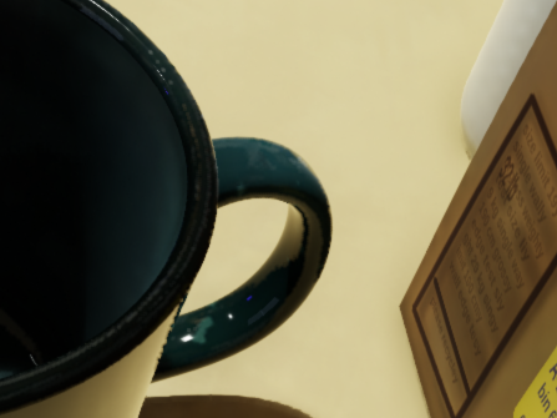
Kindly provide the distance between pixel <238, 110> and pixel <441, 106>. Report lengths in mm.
69 mm
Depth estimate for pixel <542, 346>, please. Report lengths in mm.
236 mm
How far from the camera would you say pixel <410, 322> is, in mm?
303 mm
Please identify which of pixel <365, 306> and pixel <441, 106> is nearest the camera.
pixel <365, 306>
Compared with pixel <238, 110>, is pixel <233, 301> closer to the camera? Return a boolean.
true
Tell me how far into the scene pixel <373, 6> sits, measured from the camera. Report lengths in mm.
398 mm
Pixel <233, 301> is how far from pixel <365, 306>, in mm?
59 mm
